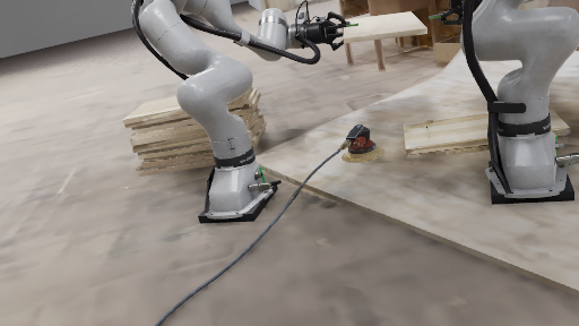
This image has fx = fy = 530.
excess range of the board located at <400, 22> relative to the spot at <575, 34> = 0.6 meters
measured depth of the spot at <267, 188> = 1.5 meters
closer: the spot at <258, 118> or the spot at <239, 137> = the spot at <239, 137>
the spot at <143, 17> range from camera = 1.5 meters
sensor-to-spot at <161, 323> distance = 1.1 meters
the spot at <361, 19> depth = 1.9 meters
